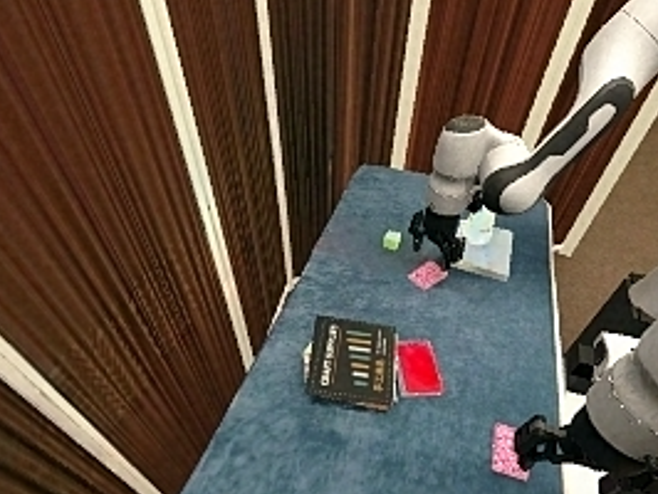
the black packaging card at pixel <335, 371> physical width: 171 millimeters
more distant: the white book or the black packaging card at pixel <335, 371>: The white book
